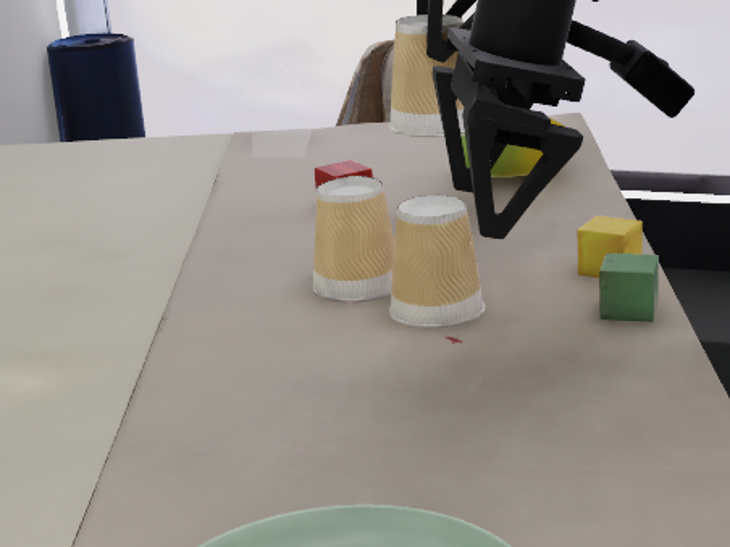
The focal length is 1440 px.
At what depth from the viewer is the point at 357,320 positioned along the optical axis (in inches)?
42.18

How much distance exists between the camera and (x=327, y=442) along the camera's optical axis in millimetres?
889

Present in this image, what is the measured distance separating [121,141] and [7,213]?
0.254 m

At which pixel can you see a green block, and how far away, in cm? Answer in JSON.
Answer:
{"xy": [632, 283], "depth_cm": 102.4}

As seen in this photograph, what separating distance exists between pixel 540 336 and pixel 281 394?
19.3 cm

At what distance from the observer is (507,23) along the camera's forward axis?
0.818 m

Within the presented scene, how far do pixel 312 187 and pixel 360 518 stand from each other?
0.686 m

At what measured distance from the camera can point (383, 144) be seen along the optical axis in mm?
1526

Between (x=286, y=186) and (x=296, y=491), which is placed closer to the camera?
(x=296, y=491)

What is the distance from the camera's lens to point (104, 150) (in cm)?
157.0

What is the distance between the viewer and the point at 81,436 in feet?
3.025

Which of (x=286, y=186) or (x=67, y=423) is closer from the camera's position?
(x=67, y=423)

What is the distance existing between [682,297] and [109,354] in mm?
1430

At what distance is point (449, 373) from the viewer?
972mm

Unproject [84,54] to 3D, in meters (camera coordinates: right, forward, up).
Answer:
(-0.455, 2.373, 0.358)

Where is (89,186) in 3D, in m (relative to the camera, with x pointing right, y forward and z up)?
(-0.272, 1.446, 0.087)

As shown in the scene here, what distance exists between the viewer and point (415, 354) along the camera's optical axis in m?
1.006

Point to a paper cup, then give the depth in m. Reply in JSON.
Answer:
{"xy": [343, 204], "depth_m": 1.087}
